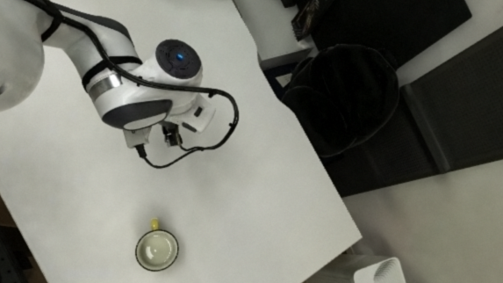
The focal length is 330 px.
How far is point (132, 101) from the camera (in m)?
0.498
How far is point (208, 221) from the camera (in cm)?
91.7
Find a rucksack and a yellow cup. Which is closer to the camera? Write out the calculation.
Rucksack: pixel (357, 98), depth: about 103.5 cm
Yellow cup: pixel (162, 252), depth: about 85.3 cm
Comparison: 85.3 < 103.5
Answer: yellow cup
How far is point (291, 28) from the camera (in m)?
1.374
